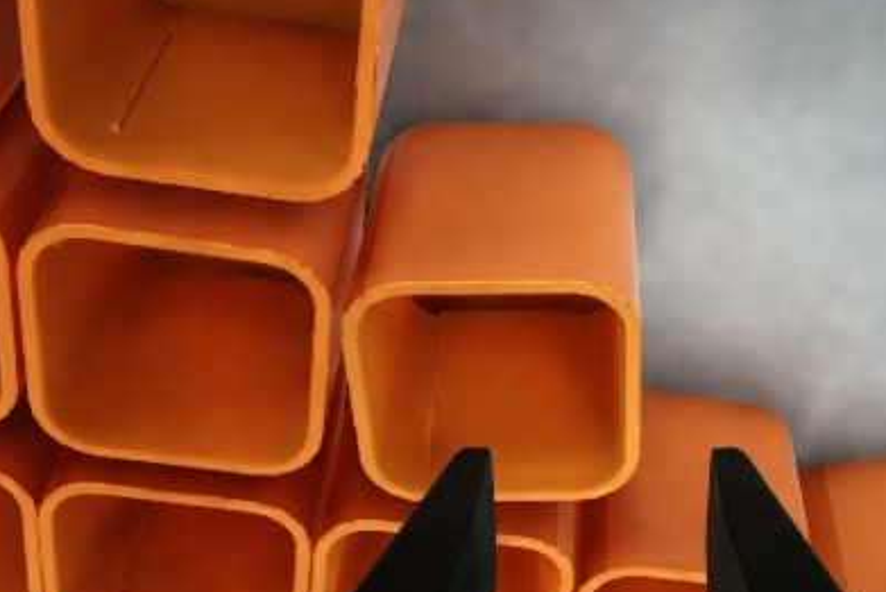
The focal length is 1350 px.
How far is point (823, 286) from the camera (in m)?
0.183
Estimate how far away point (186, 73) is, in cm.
14.5
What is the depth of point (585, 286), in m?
0.139
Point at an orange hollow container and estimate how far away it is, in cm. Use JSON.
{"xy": [433, 314], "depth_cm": 18.2}
